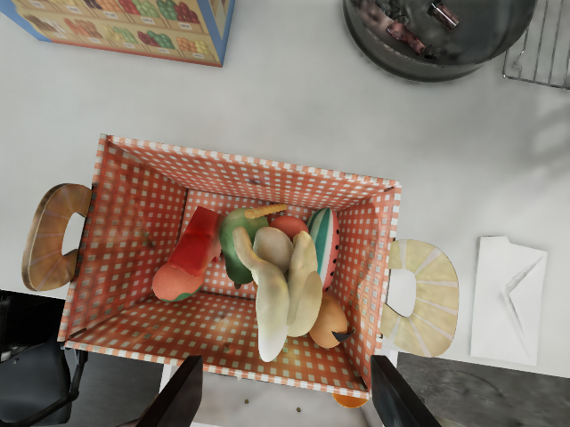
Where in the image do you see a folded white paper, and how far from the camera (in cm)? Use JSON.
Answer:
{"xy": [520, 306], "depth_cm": 23.4}

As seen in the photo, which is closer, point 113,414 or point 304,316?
point 304,316

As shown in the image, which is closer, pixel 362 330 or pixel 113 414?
pixel 362 330

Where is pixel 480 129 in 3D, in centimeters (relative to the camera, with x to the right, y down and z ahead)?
(28.6, -12.3, 25.6)

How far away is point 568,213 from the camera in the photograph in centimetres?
24.8

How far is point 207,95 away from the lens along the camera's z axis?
0.848ft

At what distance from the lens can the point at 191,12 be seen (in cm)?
19.4

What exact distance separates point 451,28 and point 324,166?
0.273 metres

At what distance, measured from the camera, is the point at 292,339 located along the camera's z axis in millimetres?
179

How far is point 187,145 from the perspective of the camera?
25.4 centimetres

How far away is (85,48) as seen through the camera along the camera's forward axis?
0.263 m

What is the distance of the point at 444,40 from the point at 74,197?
483 millimetres

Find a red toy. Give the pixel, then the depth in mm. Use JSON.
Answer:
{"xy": [200, 226], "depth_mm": 180}

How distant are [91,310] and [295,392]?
1.354ft

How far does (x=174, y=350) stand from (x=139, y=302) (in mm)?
84

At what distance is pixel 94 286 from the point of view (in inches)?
6.15

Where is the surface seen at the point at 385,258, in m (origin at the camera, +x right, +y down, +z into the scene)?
(0.084, 0.038, 0.147)

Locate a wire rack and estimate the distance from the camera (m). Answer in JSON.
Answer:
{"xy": [503, 74], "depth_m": 0.249}

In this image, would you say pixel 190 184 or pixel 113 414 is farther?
pixel 113 414

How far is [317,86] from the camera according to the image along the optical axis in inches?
10.22
